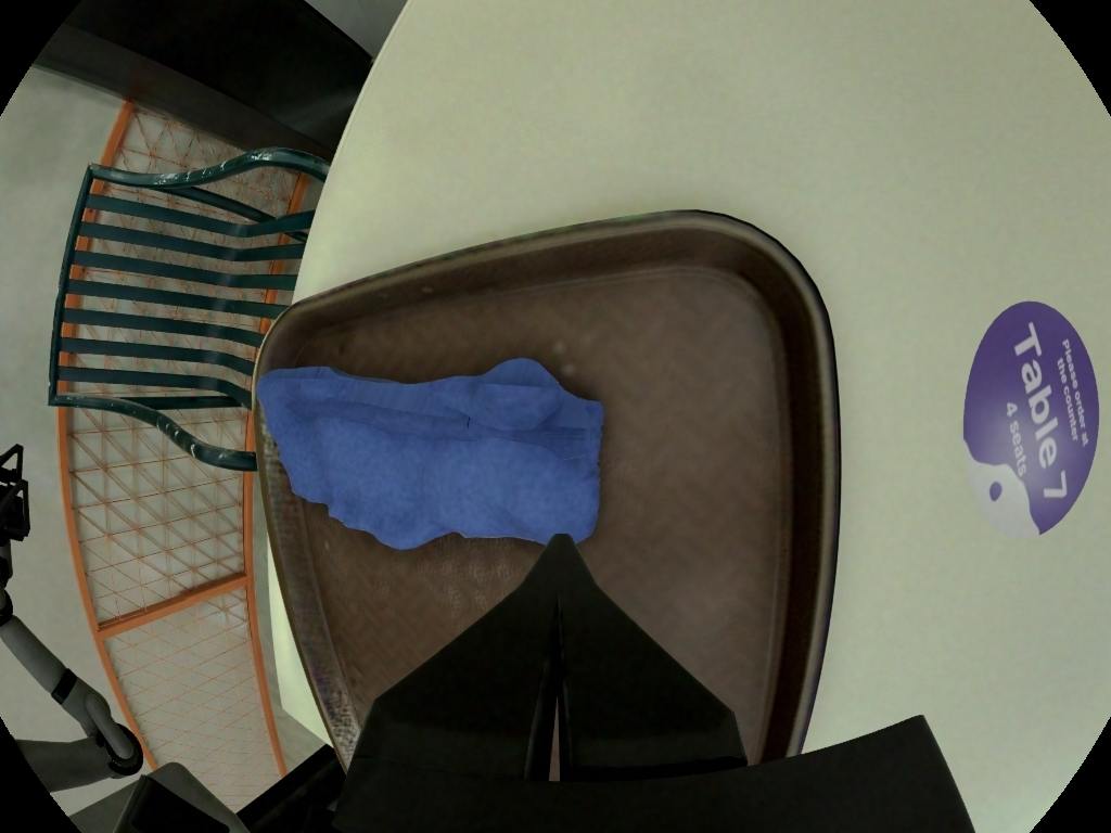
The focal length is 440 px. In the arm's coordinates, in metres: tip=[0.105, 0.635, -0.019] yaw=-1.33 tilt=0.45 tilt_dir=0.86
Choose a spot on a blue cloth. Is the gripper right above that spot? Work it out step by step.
Blue cloth: pixel (502, 459)
Spot straight below the gripper: (612, 490)
Error right in the image ≈ -0.041 m
Error up in the image ≈ 0.015 m
Image right, in the arm's axes = (cos(yaw), sin(yaw)) = (cos(-1.33), sin(-1.33)) = (0.238, -0.971)
Image up, in the arm's axes = (-sin(yaw), cos(yaw)) = (0.971, 0.238)
Move = error right × image right + error up × image up = -0.041 × (0.238, -0.971) + 0.015 × (0.971, 0.238) = (0.005, 0.043) m
Target = tip + move = (0.105, 0.635) + (0.005, 0.043) = (0.110, 0.678) m
Distance to move = √(0.005² + 0.043²) = 0.043 m
Lined up (within 0.02 m)? 0.043 ≥ 0.02, so no
